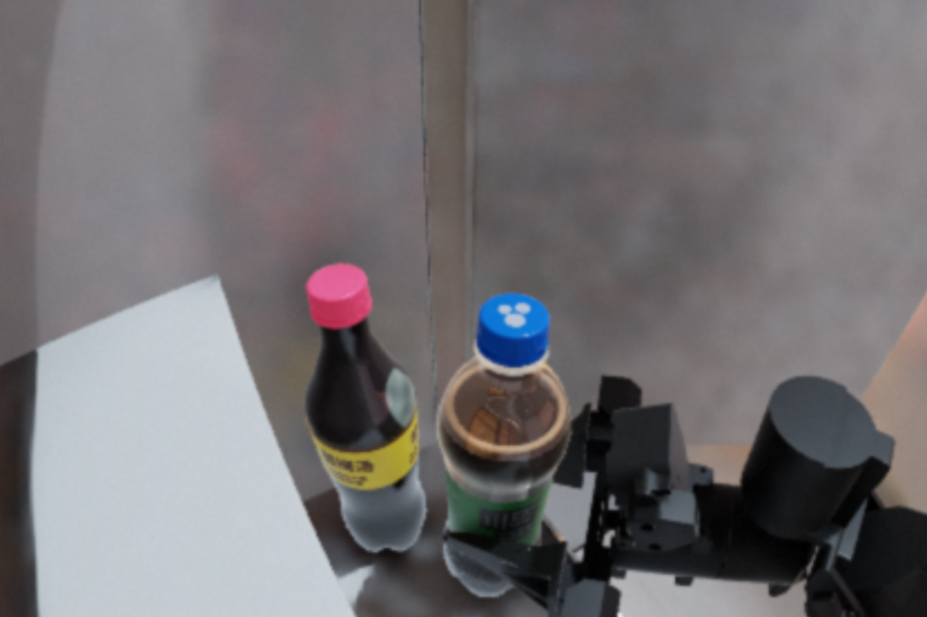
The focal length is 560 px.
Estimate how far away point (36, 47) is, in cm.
15.2
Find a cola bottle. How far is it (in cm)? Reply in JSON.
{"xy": [504, 482], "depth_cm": 25.5}
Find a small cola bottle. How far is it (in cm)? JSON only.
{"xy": [377, 486], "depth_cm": 32.9}
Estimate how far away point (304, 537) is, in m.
0.175
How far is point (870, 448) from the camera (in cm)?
20.6
